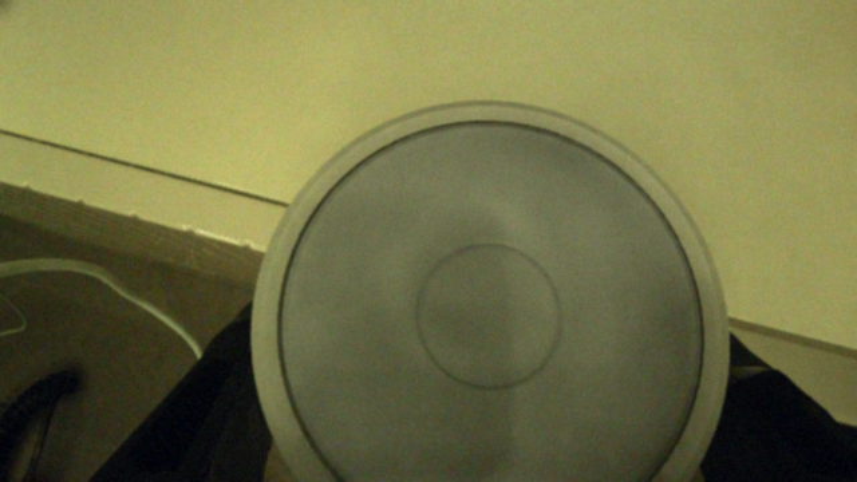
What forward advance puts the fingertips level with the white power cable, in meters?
0.158 m.
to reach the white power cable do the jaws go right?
No.
